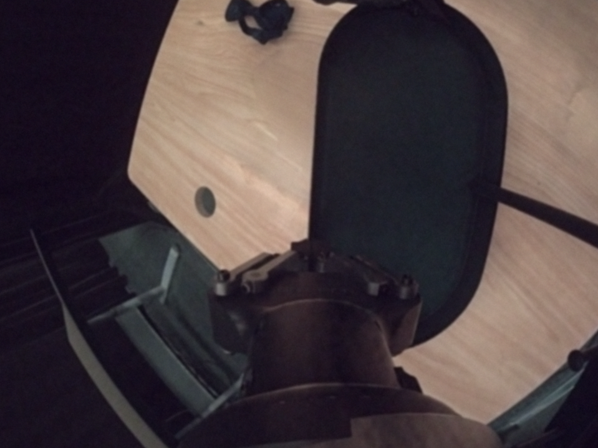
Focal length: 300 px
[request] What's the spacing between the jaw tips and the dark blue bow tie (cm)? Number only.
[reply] 28.8
